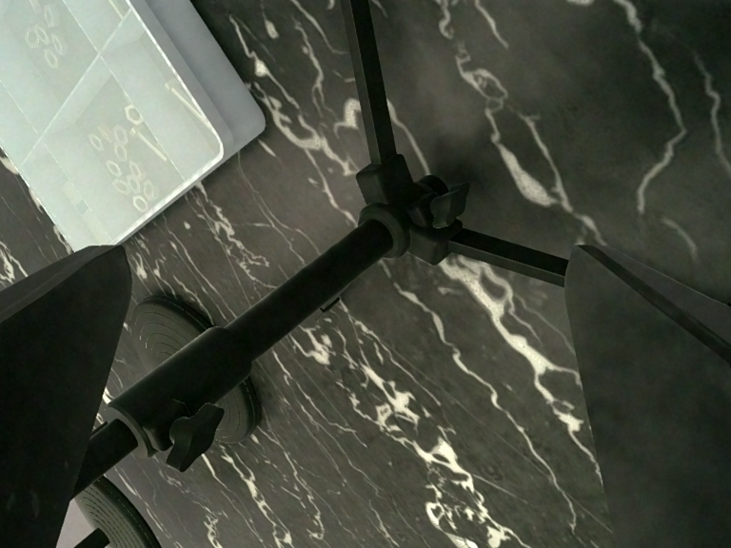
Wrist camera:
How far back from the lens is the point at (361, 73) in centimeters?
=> 28.4 centimeters.
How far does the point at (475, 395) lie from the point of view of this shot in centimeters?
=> 38.0 centimeters or so.
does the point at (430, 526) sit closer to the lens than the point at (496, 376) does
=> no
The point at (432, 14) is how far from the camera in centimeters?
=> Somewhere near 28.7 centimeters.
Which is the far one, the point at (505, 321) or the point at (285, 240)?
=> The point at (285, 240) sits farther back.
